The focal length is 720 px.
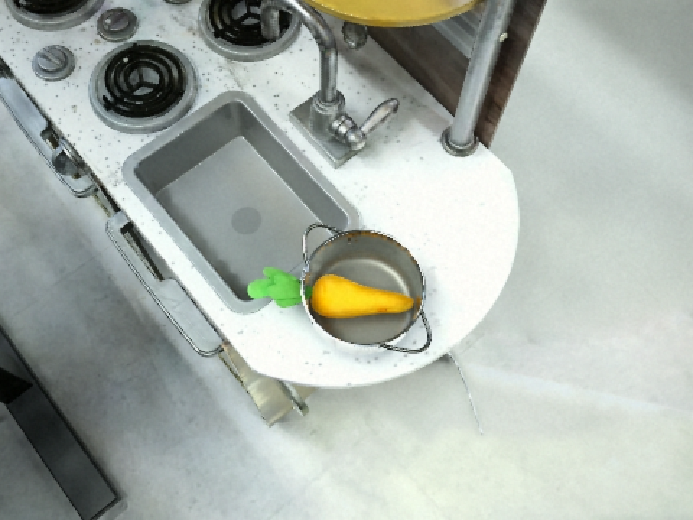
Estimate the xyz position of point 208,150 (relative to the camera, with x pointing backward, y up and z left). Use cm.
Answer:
(-93.0, 14.1, 17.9)

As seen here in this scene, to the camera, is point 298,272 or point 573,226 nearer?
point 298,272

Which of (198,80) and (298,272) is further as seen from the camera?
(198,80)

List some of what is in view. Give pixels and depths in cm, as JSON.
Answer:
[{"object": "tap spout", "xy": [301, 12], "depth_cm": 70.7}, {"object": "oven knob", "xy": [71, 166], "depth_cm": 92.1}, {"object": "carrot plush toy", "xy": [332, 292], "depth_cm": 76.0}, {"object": "tap lever", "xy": [390, 109], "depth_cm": 82.3}]

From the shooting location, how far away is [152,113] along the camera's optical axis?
0.866 meters

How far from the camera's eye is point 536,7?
2.134 feet

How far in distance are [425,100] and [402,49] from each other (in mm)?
68

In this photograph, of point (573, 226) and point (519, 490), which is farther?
point (573, 226)

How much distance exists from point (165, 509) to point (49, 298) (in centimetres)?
46.5

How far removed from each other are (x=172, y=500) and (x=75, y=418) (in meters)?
0.236

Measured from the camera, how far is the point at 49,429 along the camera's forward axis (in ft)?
4.136

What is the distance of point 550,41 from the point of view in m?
1.633

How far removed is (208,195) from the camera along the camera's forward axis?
36.13 inches

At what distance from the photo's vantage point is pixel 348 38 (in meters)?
0.853

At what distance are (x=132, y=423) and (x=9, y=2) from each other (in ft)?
2.415

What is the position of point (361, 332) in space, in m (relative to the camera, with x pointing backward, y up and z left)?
(-0.784, -0.080, -0.016)

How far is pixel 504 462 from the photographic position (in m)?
1.288

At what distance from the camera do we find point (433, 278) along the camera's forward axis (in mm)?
811
